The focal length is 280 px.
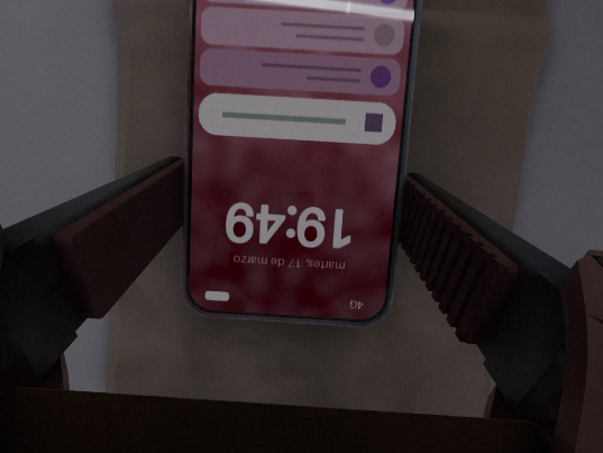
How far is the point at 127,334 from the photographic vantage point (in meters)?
0.13

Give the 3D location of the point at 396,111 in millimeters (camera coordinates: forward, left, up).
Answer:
(92, -30, 37)

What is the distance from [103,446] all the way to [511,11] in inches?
7.69

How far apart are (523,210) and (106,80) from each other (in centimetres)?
21.5

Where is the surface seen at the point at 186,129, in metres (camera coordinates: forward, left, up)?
(0.090, 0.038, 0.031)

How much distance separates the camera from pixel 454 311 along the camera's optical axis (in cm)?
6.0

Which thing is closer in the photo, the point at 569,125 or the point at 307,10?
the point at 307,10

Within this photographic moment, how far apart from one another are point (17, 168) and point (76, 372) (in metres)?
0.11

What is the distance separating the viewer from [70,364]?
0.14 m

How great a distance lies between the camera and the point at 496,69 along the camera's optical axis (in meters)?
0.14

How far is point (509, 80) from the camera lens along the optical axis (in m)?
0.14

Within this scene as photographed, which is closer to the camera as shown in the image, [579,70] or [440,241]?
[440,241]

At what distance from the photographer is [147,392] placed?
5.33 inches

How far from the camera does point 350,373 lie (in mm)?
140

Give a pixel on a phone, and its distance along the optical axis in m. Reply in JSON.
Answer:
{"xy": [261, 242], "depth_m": 0.093}

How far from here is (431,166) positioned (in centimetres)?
13.8

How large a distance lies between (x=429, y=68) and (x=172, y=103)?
121 millimetres
